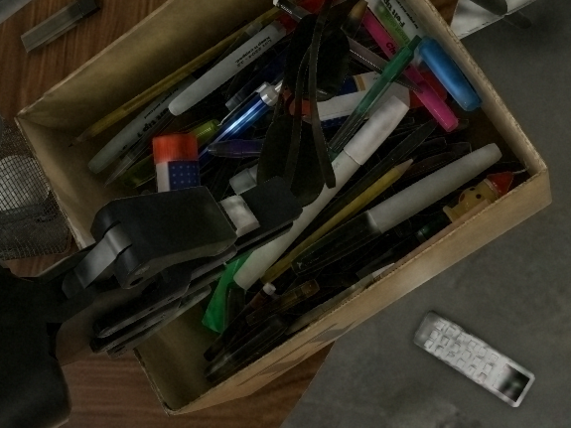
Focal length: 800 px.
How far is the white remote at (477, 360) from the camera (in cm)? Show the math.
Physical size ~ 14.1 cm
Opposite edges: (420, 323), (527, 392)
Apparent size = sqrt((527 - 420)**2 + (392 - 323)**2) = 127 px
Distance = focal length * physical size / apparent size = 800 * 14.1 / 127 = 88.8 cm
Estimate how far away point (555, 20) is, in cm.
100.8
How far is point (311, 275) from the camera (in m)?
0.475
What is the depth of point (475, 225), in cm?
39.6
